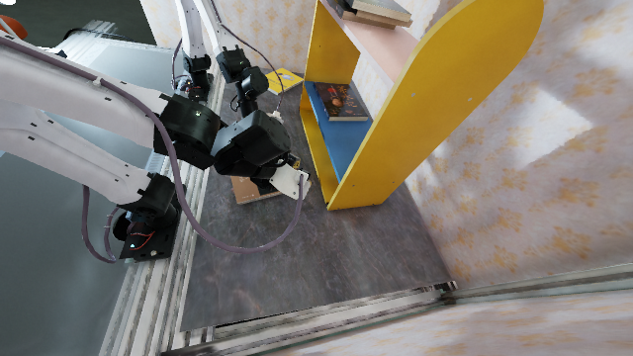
### Compare the dark book @ (x=335, y=97) with the yellow shelf @ (x=361, y=164): which one is closer to the camera?
the yellow shelf

### How far back from the lens is the surface at (x=451, y=180) (meters)?
0.583 m

### For this image, determine the depth of the surface at (x=382, y=61). In meters, please.
0.342 m

### Is the surface at (x=386, y=138) less than 0.6 m from the camera?
yep

